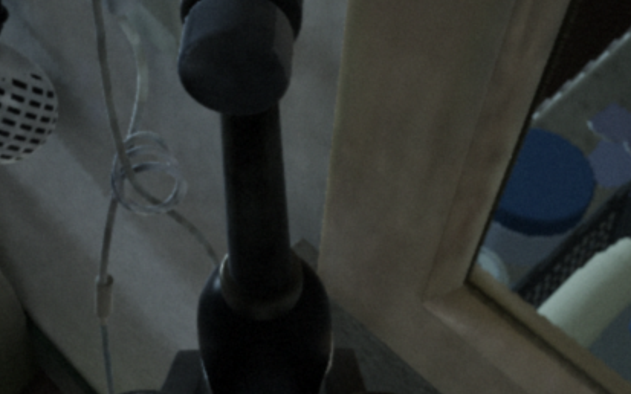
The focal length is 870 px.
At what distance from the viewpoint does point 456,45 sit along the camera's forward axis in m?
0.257

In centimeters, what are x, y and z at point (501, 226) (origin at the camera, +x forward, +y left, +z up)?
(32.1, -6.8, -1.1)

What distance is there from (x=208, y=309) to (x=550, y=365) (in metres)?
0.227

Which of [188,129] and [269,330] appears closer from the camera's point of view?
[269,330]

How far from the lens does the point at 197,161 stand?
49.2cm

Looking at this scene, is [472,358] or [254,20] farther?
[472,358]

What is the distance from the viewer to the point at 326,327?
0.498ft

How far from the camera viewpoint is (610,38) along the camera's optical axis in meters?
0.238

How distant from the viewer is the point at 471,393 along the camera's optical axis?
377mm

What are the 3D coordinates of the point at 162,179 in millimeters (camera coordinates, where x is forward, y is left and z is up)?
(550, 97, 11)

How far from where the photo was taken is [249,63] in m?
0.087

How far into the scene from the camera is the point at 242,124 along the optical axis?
0.352 feet

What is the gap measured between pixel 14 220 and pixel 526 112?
31.77 inches

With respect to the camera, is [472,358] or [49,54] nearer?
[472,358]

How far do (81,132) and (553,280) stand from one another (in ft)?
1.301

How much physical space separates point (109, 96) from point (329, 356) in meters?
0.280

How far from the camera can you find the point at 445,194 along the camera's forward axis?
305mm
